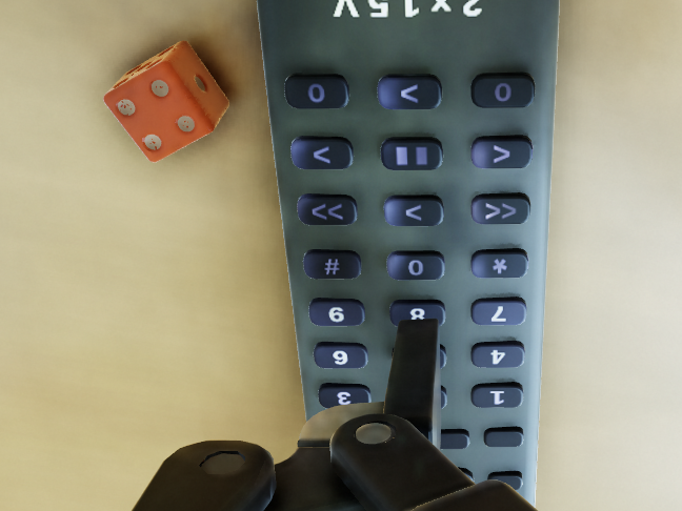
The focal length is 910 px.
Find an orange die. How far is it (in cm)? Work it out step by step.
Location: (166, 120)
Endpoints: (126, 132), (210, 73)
Span in the image = sqrt((210 - 126)^2 + (132 - 73)^2) = 103 px
Physical span ≈ 1.9 cm
Depth = focal length * physical span / span in the image = 910 * 1.9 / 103 = 16.8 cm
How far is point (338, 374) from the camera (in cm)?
17.6
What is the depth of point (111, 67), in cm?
16.8
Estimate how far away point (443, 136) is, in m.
0.15
